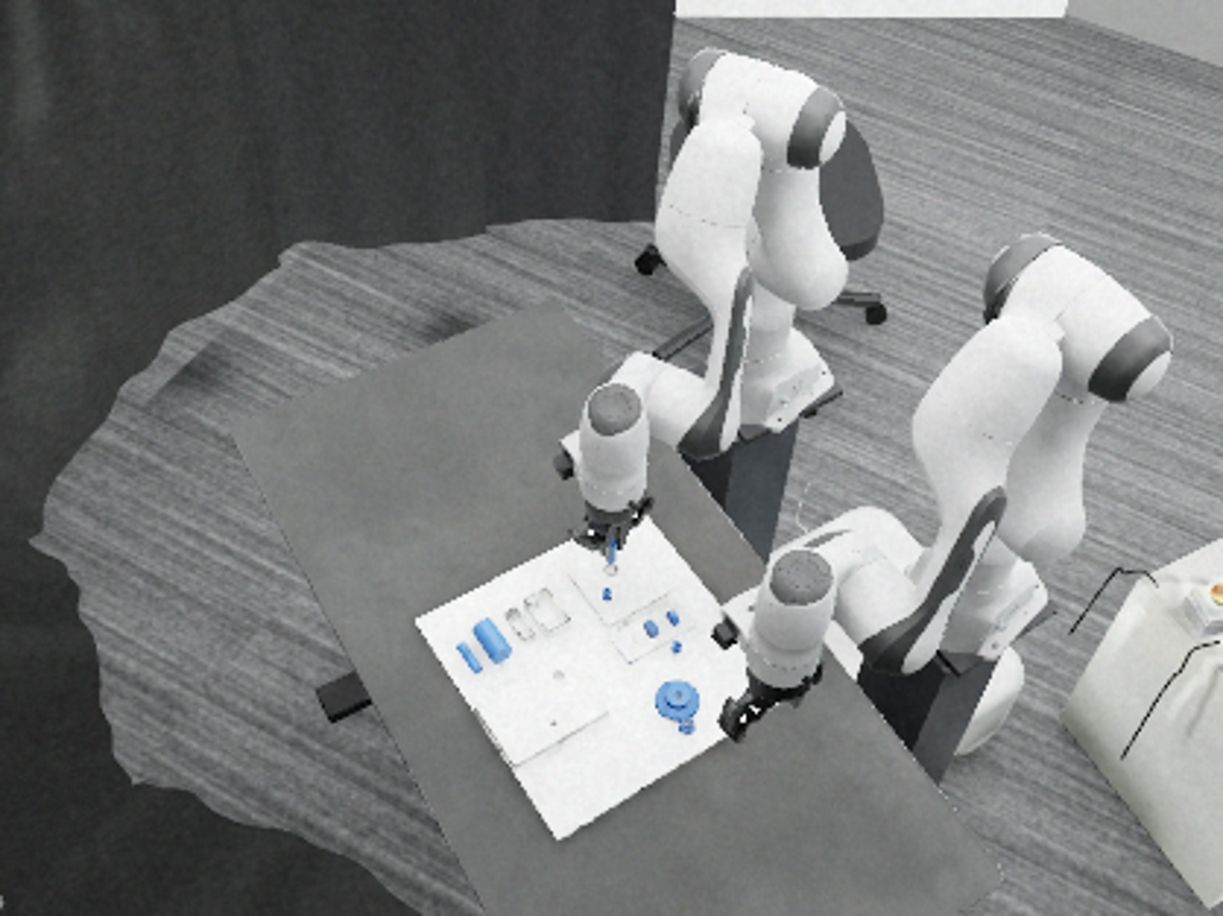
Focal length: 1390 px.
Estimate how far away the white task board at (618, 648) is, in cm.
203.2
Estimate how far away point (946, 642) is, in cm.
198.0
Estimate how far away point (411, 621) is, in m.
1.980
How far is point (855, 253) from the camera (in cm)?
297.6
